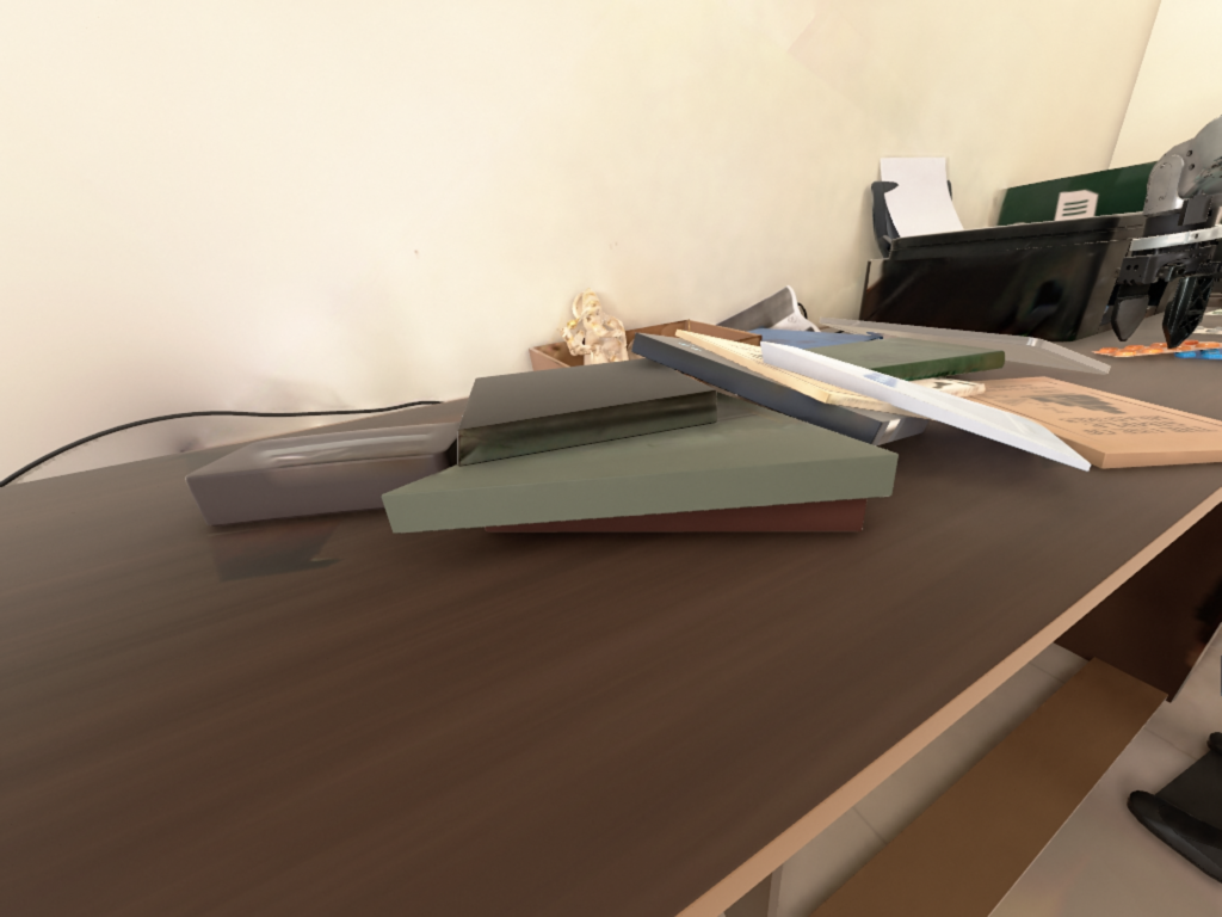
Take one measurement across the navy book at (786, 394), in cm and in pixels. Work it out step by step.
Physical size ~ 23.0 cm
Edges: (632, 344), (911, 435)
Size in the image = sqrt((911 - 632)**2 + (435 - 344)**2) = 293 px
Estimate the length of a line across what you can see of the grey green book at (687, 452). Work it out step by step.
Physical size ~ 24.1 cm
Edges: (438, 471), (857, 440)
Size in the image = sqrt((857 - 438)**2 + (471 - 440)**2) = 420 px
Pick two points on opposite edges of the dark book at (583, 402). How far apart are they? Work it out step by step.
Physical size ~ 16.7 cm
Edges: (459, 423), (702, 383)
Size in the image = sqrt((702 - 459)**2 + (423 - 383)**2) = 246 px
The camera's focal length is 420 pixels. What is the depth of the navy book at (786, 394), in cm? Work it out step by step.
Depth = focal length * physical size / size in the image = 420 * 23.0 / 293 = 33.0 cm
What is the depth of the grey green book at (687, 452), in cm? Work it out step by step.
Depth = focal length * physical size / size in the image = 420 * 24.1 / 420 = 24.1 cm
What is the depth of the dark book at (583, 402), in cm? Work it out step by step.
Depth = focal length * physical size / size in the image = 420 * 16.7 / 246 = 28.5 cm
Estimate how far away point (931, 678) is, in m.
0.155
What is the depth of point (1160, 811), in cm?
68.3
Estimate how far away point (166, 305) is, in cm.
46.7
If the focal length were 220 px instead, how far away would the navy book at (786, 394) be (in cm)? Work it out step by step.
Depth = focal length * physical size / size in the image = 220 * 23.0 / 293 = 17.3 cm
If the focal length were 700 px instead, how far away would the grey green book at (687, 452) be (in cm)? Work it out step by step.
Depth = focal length * physical size / size in the image = 700 * 24.1 / 420 = 40.2 cm
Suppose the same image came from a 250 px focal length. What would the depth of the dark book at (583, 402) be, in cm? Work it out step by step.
Depth = focal length * physical size / size in the image = 250 * 16.7 / 246 = 17.0 cm
